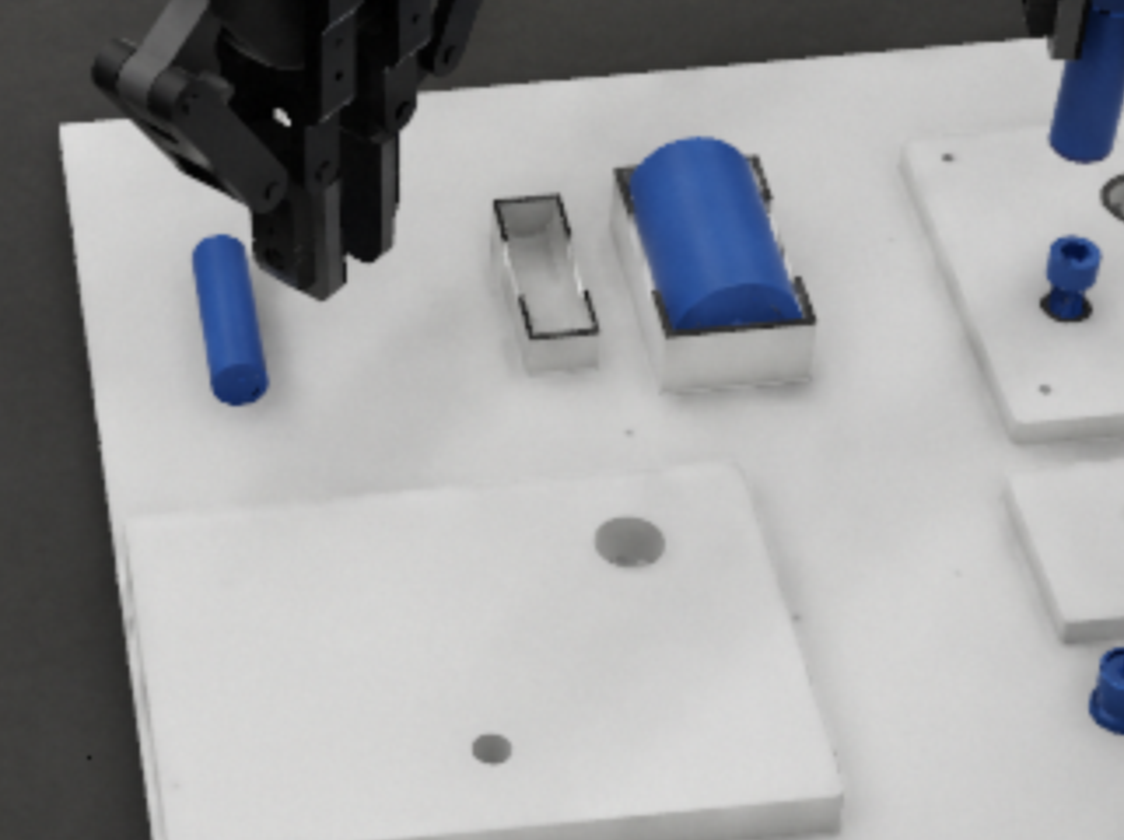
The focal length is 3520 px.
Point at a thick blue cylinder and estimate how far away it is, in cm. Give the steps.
Location: (730, 250)
Opposite edges: (648, 260), (769, 217)
Size in pixels = sqrt((769 - 648)**2 + (260 - 217)**2) = 128 px
Actual size ~ 3.3 cm
Distance = focal length * actual size / size in pixels = 3520 * 3.3 / 128 = 90.8 cm
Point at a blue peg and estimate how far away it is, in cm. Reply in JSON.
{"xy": [1094, 96], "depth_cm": 86.3}
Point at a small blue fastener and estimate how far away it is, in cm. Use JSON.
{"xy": [1080, 253], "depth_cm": 88.8}
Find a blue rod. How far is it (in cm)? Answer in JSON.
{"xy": [232, 302], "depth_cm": 90.1}
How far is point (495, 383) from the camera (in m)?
0.897
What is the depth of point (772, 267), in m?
0.880
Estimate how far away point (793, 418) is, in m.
0.884
